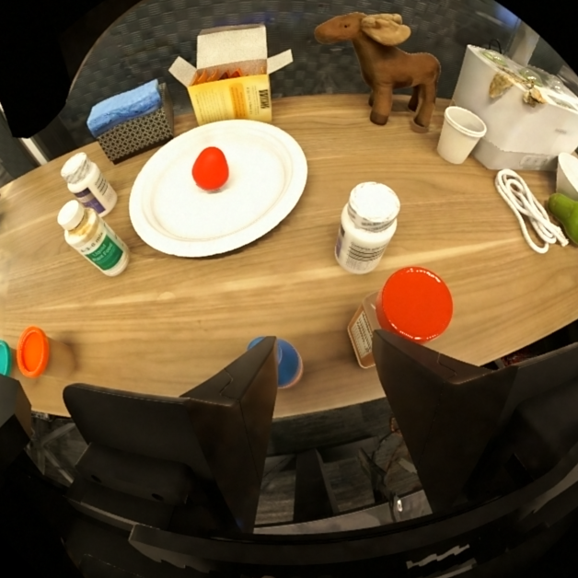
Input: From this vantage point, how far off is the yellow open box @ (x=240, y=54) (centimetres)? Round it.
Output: 31 centimetres
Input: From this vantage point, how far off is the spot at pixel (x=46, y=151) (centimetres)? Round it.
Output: 37 centimetres
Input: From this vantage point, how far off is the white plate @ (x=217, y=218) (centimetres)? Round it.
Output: 29 centimetres
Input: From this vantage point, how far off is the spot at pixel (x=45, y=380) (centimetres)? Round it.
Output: 23 centimetres
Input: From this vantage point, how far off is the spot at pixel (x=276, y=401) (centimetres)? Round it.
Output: 22 centimetres
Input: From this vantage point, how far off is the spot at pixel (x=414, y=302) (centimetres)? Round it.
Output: 14 centimetres
